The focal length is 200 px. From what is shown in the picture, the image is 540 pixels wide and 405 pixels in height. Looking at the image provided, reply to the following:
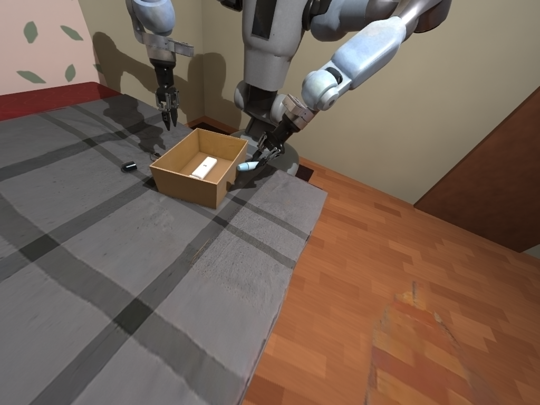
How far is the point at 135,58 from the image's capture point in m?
1.259

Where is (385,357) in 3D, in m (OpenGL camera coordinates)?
(0.515, -0.691, -0.871)

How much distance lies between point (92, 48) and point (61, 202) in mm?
1010

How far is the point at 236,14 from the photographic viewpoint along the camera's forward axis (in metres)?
1.454

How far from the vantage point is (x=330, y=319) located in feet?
3.062

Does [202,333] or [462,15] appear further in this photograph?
[462,15]

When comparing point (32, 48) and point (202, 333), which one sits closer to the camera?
point (202, 333)

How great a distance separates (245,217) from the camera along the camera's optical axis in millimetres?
679

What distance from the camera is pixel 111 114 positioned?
2.922 feet

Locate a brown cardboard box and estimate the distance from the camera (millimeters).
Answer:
[202, 141], 841 millimeters

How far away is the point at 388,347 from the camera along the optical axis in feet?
2.962

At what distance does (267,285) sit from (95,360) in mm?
369

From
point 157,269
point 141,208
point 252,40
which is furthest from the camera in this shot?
point 252,40

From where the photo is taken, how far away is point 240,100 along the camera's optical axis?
39.73 inches

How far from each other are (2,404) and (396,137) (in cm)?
200.6

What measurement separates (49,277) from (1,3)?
1.125 metres

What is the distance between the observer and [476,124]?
1265mm

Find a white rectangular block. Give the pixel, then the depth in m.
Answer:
(203, 171), 0.770 m

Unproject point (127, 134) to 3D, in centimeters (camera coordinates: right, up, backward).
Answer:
(-61.2, 29.3, -83.7)
